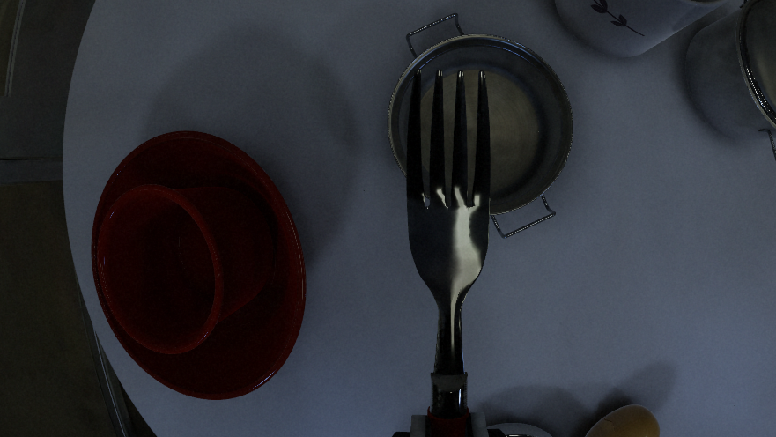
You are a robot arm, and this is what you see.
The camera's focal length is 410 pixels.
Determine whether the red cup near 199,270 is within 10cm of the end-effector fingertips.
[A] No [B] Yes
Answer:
A
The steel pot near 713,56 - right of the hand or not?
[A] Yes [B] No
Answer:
A
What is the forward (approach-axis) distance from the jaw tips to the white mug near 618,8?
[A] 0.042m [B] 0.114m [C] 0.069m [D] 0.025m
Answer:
C
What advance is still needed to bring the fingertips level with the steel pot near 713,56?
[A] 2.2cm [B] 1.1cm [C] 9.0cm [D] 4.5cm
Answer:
C
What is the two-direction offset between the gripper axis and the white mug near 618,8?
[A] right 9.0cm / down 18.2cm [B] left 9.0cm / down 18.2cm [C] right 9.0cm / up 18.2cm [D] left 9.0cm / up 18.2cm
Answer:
C
